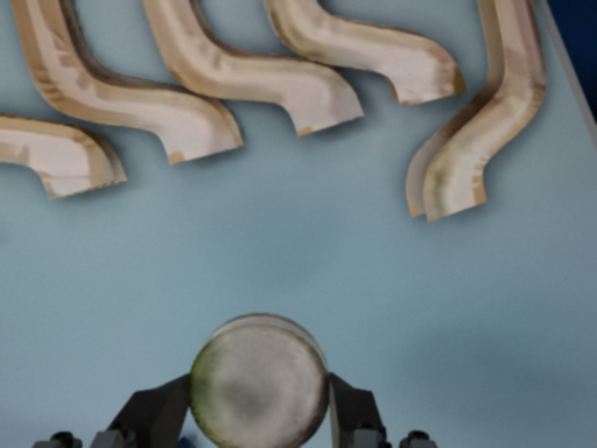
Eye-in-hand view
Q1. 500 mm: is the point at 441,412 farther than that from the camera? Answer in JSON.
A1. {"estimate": false}

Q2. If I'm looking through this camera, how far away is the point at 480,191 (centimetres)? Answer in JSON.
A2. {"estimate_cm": 27.0}

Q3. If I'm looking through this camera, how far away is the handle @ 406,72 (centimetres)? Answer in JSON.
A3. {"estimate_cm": 26.4}

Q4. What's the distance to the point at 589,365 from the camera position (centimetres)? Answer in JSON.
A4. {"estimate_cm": 29.4}

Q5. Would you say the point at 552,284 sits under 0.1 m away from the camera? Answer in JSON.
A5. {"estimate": false}

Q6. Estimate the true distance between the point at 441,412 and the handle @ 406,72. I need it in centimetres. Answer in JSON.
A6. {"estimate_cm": 18.9}

